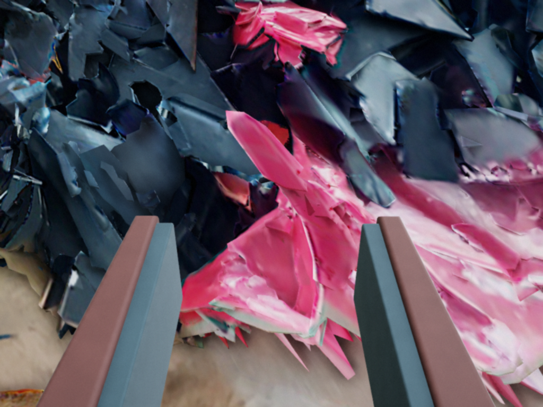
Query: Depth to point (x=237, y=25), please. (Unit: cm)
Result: About 33.2 cm
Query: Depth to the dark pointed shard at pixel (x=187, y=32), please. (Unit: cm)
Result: About 33.8 cm
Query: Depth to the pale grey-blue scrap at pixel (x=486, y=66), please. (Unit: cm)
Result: About 29.9 cm
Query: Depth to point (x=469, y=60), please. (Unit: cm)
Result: About 29.9 cm
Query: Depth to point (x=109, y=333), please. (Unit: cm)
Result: About 7.2 cm
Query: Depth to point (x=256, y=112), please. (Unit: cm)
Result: About 32.8 cm
